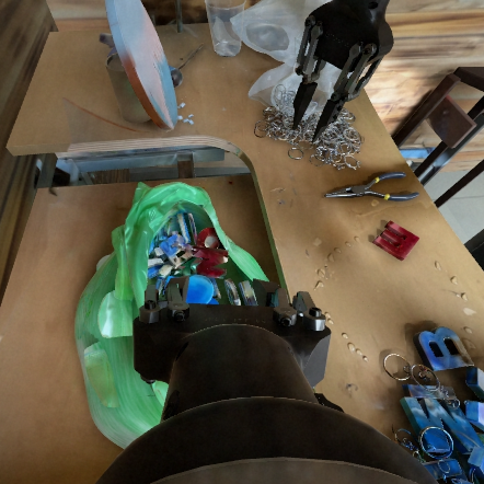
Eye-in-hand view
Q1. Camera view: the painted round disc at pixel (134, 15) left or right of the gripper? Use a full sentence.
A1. Relative to the end effector, the painted round disc at pixel (134, 15) falls on the left.

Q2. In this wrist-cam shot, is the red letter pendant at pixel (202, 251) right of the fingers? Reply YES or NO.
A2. NO

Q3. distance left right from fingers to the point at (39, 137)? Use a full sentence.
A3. Taken left-right from the claw, the point at (39, 137) is located 11.5 in to the left.

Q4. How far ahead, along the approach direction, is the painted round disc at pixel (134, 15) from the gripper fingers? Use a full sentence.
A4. Along the tool axis, the painted round disc at pixel (134, 15) sits beyond the tool tip by 6.5 in.

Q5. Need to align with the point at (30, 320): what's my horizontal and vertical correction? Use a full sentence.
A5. Aiming the tool tip at the point at (30, 320) without moving forward requires 9.9 in to the left and 3.3 in down.

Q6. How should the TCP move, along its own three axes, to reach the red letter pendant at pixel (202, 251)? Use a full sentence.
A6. The hand-frame displacement from the fingertips to the red letter pendant at pixel (202, 251) is 0.8 in to the left, 0.4 in up and 3.7 in forward.

